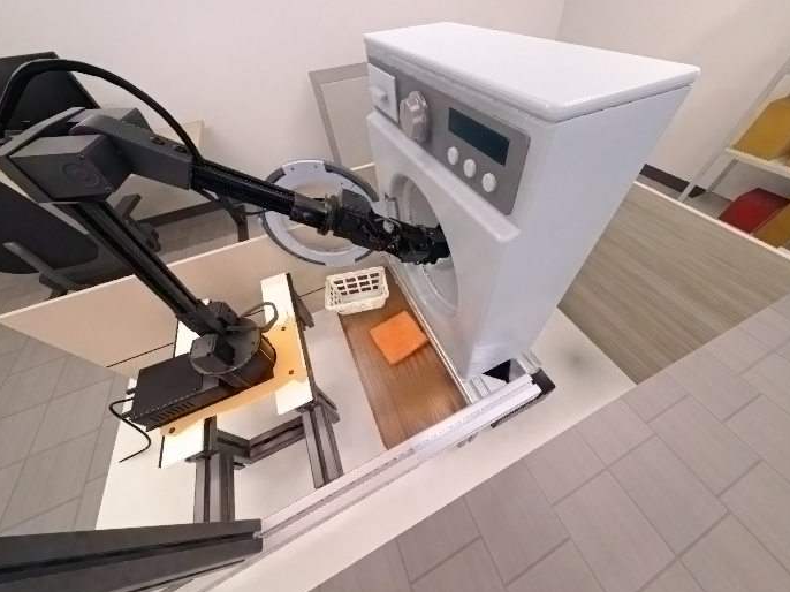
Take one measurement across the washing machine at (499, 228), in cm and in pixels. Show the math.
Actual size ≈ 44.8 cm
Edge pixels: (473, 377), (534, 37)
Size in the image = √((534 - 473)² + (377 - 37)²) = 345 px
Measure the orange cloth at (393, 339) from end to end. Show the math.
Actual size ≈ 10.2 cm
Edge pixels: (380, 348), (416, 324)
Size in the image = √((416 - 380)² + (348 - 324)²) = 43 px
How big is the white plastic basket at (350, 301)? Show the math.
Actual size ≈ 15.0 cm
Edge pixels: (324, 297), (387, 285)
Size in the image = √((387 - 324)² + (297 - 285)²) = 64 px
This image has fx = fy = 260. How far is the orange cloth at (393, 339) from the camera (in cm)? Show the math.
Depth = focal length · actual size / size in the image = 260 · 10.2 / 43 = 61.7 cm
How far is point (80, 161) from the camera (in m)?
0.177
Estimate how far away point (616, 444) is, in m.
1.197
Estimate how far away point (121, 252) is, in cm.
26.7
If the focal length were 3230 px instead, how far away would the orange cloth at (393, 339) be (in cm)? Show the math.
Depth = focal length · actual size / size in the image = 3230 · 10.2 / 43 = 766.2 cm
